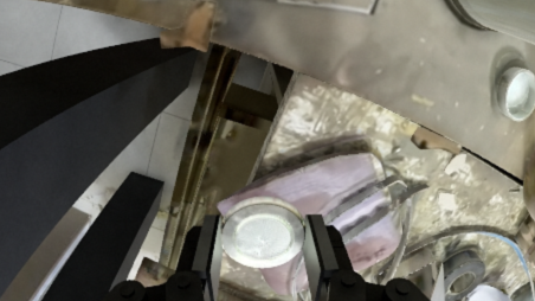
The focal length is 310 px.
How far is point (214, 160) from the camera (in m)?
0.644
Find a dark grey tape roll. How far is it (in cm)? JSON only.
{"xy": [471, 275], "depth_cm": 27.5}
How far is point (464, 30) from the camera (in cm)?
11.6
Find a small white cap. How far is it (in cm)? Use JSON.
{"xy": [243, 241], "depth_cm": 13.3}
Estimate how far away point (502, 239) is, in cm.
26.5
